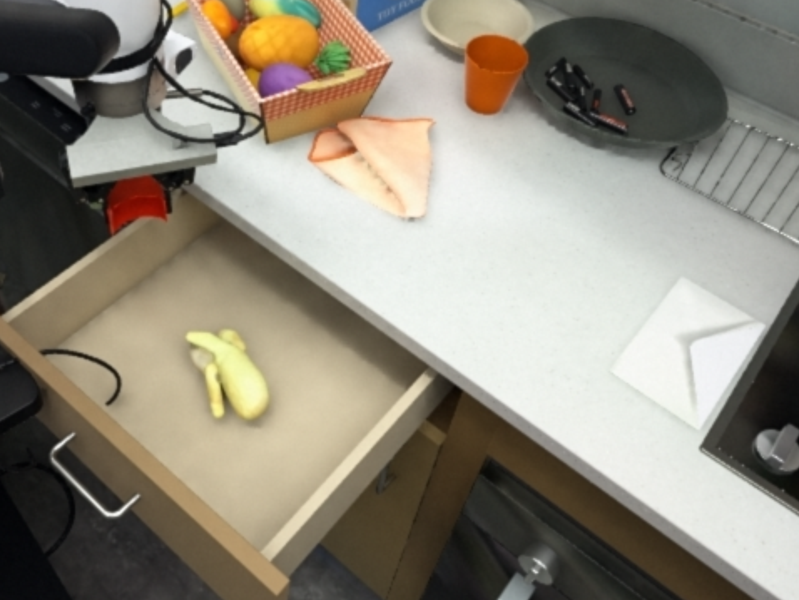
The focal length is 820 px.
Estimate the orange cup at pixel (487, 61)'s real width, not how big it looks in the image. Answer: My estimate is 6.8 cm.
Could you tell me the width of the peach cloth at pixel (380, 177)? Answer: Roughly 15.1 cm.
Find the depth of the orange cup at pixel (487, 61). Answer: Maybe 108.9 cm.
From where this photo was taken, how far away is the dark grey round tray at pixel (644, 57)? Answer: Roughly 116.1 cm from the viewpoint.
